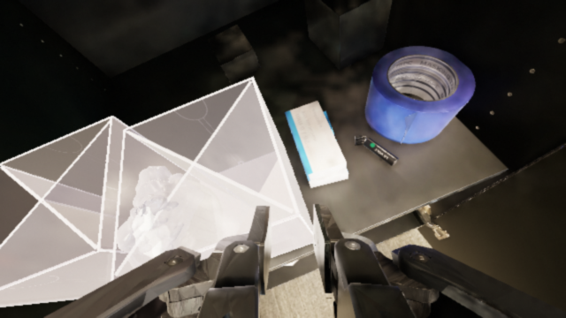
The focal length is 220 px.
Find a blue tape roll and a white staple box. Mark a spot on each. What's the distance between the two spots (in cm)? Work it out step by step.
Blue tape roll: pixel (399, 123), depth: about 28.6 cm
White staple box: pixel (341, 174), depth: about 30.0 cm
Gap across the image: about 9.7 cm
Depth gap = 30.0 - 28.6 = 1.4 cm
Distance = sqrt(gap across the image^2 + depth gap^2) = sqrt(9.7^2 + 1.4^2) = 9.8 cm
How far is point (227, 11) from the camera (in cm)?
54.2
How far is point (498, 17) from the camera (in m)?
0.221
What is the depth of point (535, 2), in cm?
19.0
